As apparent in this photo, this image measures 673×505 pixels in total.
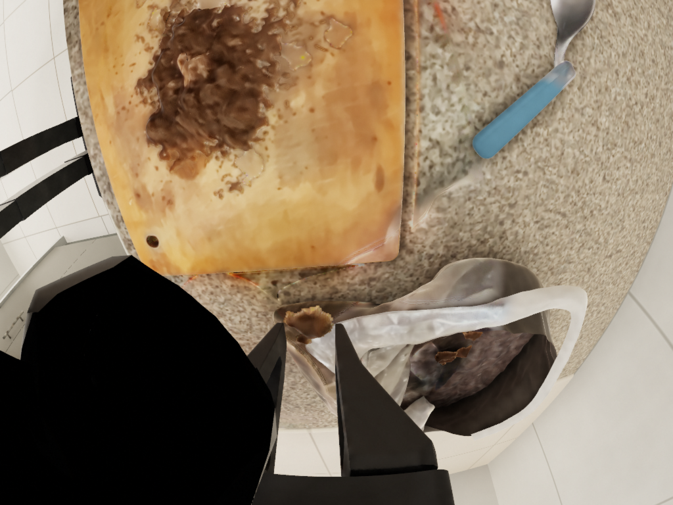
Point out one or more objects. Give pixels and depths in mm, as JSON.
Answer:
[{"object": "wooden cutting board", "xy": [298, 183], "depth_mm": 188}, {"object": "blue-handled metal utensil", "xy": [547, 87], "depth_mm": 144}]

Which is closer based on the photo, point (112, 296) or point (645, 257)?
point (112, 296)

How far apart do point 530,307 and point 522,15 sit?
0.195 m

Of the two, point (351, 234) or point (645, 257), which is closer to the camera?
point (351, 234)

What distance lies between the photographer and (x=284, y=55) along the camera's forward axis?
142 millimetres

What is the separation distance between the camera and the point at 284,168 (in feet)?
0.595

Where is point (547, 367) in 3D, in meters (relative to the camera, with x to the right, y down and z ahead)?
(0.188, 0.102, 0.206)

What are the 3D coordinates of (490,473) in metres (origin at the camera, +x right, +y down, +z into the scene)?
(0.517, 0.740, 0.713)

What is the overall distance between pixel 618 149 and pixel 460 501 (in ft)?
3.346

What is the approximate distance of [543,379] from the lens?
20.6cm

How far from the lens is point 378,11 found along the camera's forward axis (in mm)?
128

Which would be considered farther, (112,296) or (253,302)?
(253,302)

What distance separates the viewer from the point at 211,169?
7.03 inches

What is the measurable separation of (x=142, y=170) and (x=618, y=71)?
39.5 cm

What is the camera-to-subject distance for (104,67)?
12.8 centimetres

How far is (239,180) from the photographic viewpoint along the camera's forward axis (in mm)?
184

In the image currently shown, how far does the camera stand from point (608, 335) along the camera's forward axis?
33.7 cm

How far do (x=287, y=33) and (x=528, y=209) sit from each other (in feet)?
0.743
